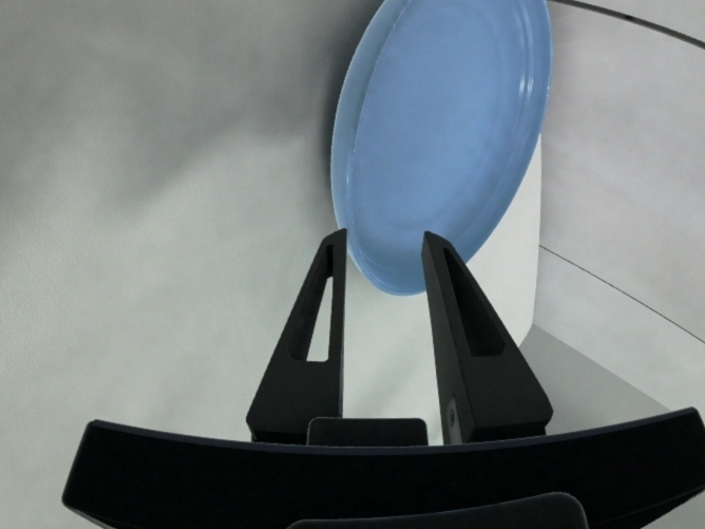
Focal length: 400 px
1. Depth of the surface at (x=437, y=260) from the viewer? Answer in inches. Tell me briefly.
About 4in.
2. Depth of the surface at (x=378, y=390) from the viewer? Answer in inches. Tell me briefly.
About 14in.
3. Depth of the surface at (x=122, y=215) from the viewer? Answer in inches. Tell me briefly.
About 4in.
4. Depth of the surface at (x=165, y=366) from the viewer? Answer in inches. Tell me briefly.
About 6in.
5. Depth of the surface at (x=628, y=357) from the viewer? Answer in inches. Tell me briefly.
About 25in.
6. Depth of the surface at (x=544, y=244) from the viewer? Answer in inches. Tell me briefly.
About 21in.
7. Please compute the straight-line distance between the surface at (x=544, y=244) and the surface at (x=437, y=260). Answer in inches. Tell me briefly.
About 20in, straight-line.
